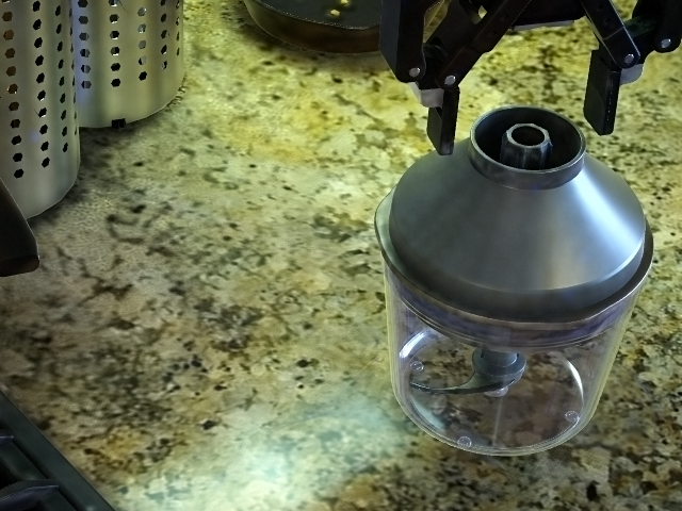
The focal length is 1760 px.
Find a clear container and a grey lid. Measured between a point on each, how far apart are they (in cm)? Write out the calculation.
Clear container: pixel (468, 385), depth ≈ 86.6 cm
Grey lid: pixel (525, 254), depth ≈ 82.5 cm
Offset across the image ≈ 6.9 cm
Depth offset = 86.6 - 82.5 = 4.1 cm
Straight-line distance = √(offset across the image² + depth offset²) = √(6.9² + 4.1²) = 8.0 cm
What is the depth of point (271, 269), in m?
1.023
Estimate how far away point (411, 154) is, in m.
1.122
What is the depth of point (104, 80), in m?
1.102
